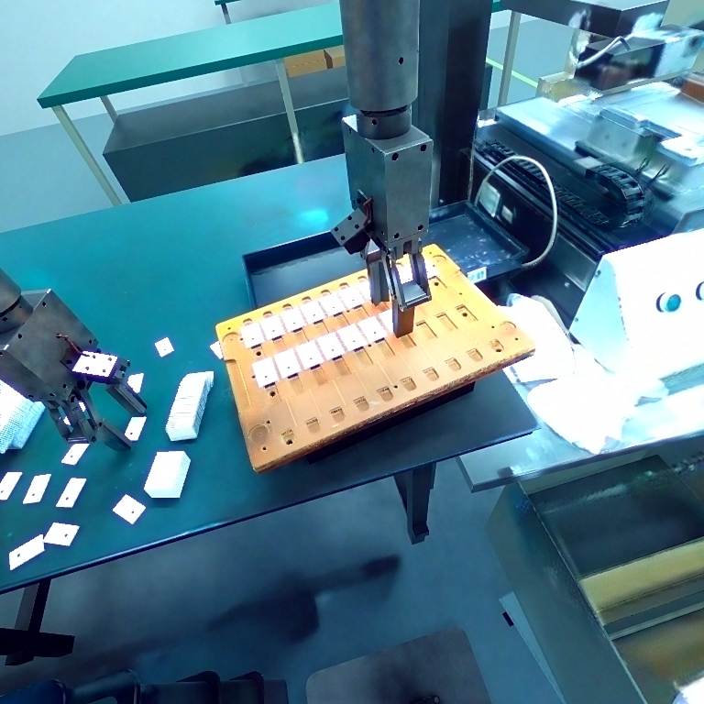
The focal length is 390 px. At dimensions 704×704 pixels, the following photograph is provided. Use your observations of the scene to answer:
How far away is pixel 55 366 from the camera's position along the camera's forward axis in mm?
388

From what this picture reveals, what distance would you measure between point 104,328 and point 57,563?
1.263ft

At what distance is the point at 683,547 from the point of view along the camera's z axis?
74.4cm

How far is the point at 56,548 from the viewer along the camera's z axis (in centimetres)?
44.2

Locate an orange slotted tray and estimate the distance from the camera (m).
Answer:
[326, 402], 0.401 m

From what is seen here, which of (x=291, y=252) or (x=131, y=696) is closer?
(x=131, y=696)

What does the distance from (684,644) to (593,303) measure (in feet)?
2.089

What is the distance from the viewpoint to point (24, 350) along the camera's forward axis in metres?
0.356

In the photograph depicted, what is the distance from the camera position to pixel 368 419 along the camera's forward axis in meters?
0.385

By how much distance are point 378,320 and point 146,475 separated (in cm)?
35.0

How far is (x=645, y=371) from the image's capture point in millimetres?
604

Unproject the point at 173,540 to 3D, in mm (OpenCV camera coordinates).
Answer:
(-206, 218, 447)

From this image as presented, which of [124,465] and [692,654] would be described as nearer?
[124,465]

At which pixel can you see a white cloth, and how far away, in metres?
[594,412], 0.610 metres

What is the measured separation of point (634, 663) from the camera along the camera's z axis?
2.244 ft

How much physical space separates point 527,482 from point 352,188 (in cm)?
73.2

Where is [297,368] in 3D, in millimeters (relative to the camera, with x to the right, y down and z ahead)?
(-61, 19, 432)

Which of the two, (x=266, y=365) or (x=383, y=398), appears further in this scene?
(x=266, y=365)

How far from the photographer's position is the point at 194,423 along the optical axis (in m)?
0.510
